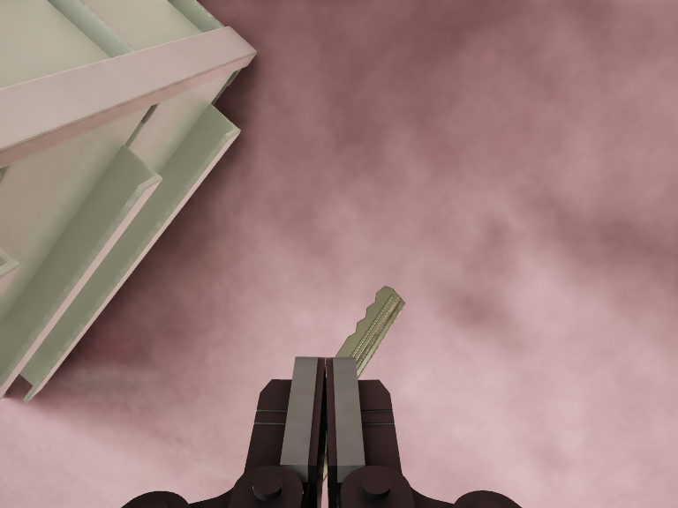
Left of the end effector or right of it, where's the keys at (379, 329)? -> Confirmed: right.
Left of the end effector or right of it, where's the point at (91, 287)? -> Confirmed: left.
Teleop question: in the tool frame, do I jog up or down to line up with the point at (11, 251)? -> It's up.
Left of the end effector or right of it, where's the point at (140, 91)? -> Confirmed: left.
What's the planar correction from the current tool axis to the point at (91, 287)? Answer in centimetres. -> Go 9.6 centimetres to the left and 4.3 centimetres down.
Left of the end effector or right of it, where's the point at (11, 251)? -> Confirmed: left.
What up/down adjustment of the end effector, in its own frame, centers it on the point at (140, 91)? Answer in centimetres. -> The gripper's vertical error to the point at (140, 91), expressed in its own frame, is 5.8 centimetres up.
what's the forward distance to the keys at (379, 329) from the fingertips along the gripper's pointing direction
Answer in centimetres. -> 4.4 centimetres ahead.
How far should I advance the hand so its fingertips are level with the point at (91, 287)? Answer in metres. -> 0.131 metres ahead.
